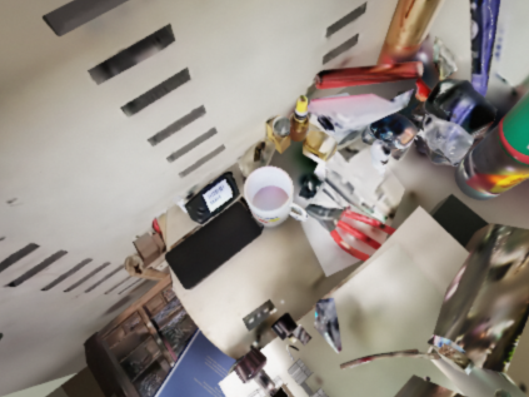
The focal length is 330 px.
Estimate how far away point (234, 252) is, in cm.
60.0
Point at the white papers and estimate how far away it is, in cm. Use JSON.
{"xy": [382, 189], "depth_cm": 64.1}
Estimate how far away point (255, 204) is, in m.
0.63
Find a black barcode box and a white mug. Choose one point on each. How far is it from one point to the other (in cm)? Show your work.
Black barcode box: at (223, 192), depth ≈ 61.3 cm
White mug: at (273, 193), depth ≈ 63.7 cm
Difference across the image ≈ 9.2 cm
Depth difference = 63.7 − 61.3 = 2.4 cm
Distance = √(difference across the image² + depth difference²) = √(9.2² + 2.4²) = 9.5 cm
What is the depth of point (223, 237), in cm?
60.9
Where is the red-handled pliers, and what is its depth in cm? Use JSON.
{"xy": [318, 212], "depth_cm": 62.4}
